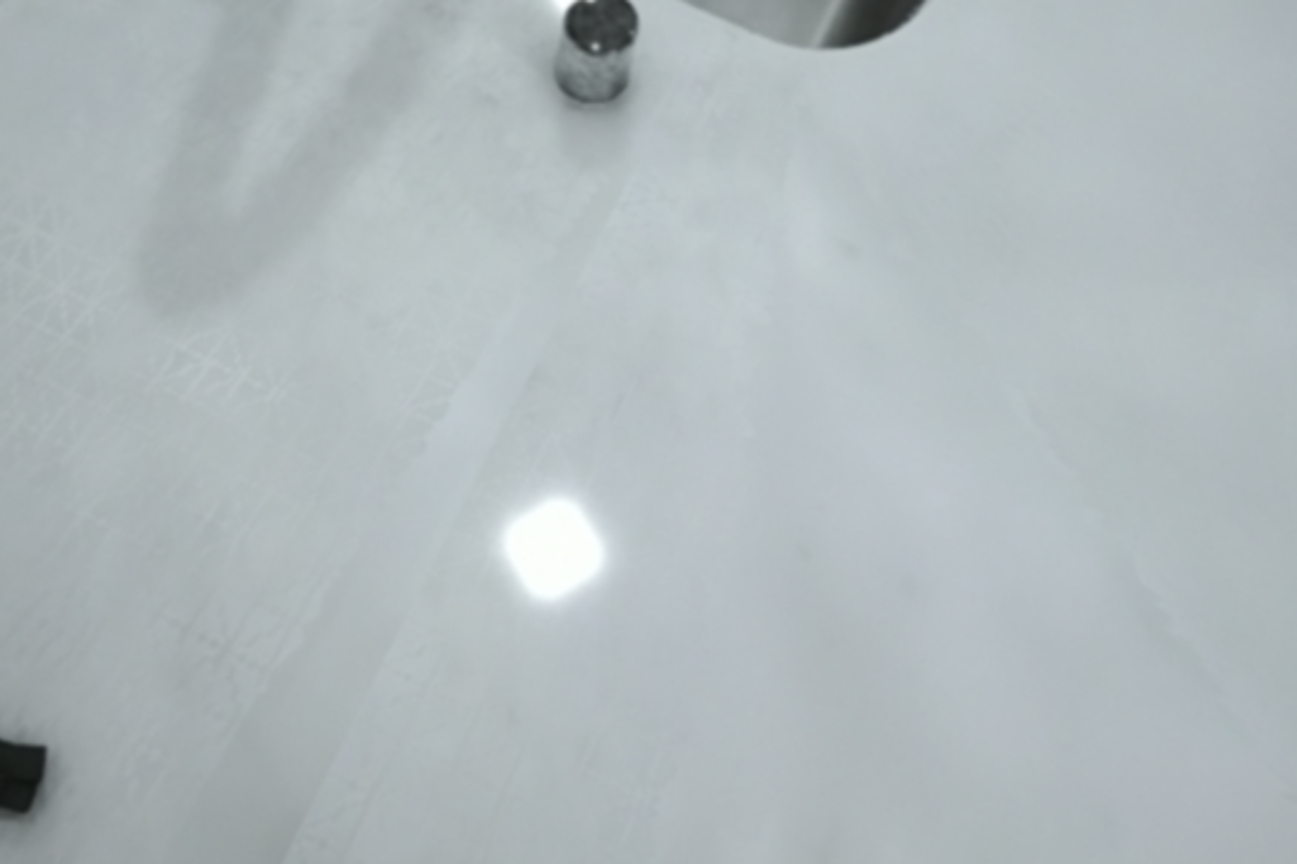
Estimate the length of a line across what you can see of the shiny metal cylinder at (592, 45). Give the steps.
Actual span ≈ 4.3 cm
Edges: (558, 40), (634, 53)
Span in the image = √((634 - 558)² + (53 - 40)²) = 77 px
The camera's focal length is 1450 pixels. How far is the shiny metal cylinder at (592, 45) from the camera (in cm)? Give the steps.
Distance from the camera = focal length × actual span / span in the image = 1450 × 4.3 / 77 = 81.0 cm
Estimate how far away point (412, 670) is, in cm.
74.2
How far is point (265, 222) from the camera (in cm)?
82.1
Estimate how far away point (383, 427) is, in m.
0.783
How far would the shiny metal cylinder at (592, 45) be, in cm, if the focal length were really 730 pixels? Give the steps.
Distance from the camera = focal length × actual span / span in the image = 730 × 4.3 / 77 = 40.8 cm
